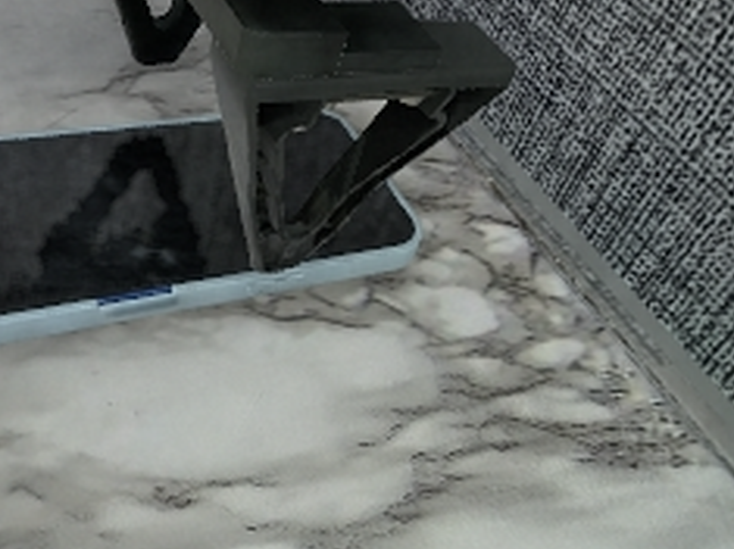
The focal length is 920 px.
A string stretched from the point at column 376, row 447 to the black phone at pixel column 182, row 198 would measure 3.7 in.
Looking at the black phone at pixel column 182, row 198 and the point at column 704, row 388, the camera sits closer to the black phone at pixel column 182, row 198.
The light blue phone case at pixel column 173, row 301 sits 9.9 in from the camera.
